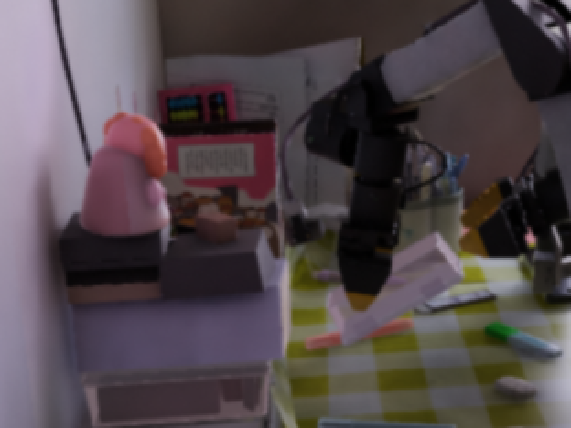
[request] Which one is closer up, the grey box @ column 189, row 255 or the point at column 200, row 2?
(1) the grey box @ column 189, row 255 (2) the point at column 200, row 2
[reply] 1
[request] Which one is closer up, the plastic storage box @ column 441, row 267 or the pink figurine @ column 118, row 183?
(1) the pink figurine (2) the plastic storage box
[reply] 1
[request] Which one is closer up, the storage box lid @ column 174, row 370 or the point at column 304, row 64?
(1) the storage box lid @ column 174, row 370 (2) the point at column 304, row 64
[reply] 1
[request] Which one is closer up, the point at column 478, row 172 or the point at column 88, row 202?
(1) the point at column 88, row 202 (2) the point at column 478, row 172
[reply] 1
[request] Which one is closer up, the point at column 207, row 150 or the point at column 555, row 136?
(1) the point at column 207, row 150 (2) the point at column 555, row 136
[reply] 2
[request] What's the range from the camera to the point at column 253, row 266?
(1) 1.15m (2) 0.72m
[reply] 1
